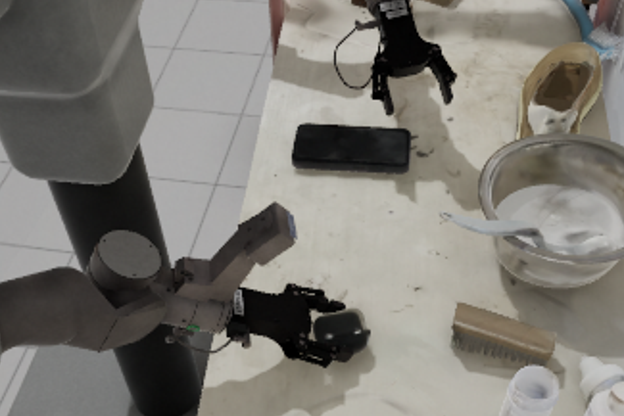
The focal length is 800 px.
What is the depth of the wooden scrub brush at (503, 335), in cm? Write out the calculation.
Actual size ≈ 11.1 cm
Endpoints: (453, 325), (554, 346)
Size in the image = √((554 - 453)² + (346 - 325)²) = 103 px
Depth = focal length × actual size / size in the image = 800 × 11.1 / 103 = 86.2 cm
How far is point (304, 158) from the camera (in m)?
1.111
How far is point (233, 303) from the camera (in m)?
0.837
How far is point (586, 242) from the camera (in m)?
0.958
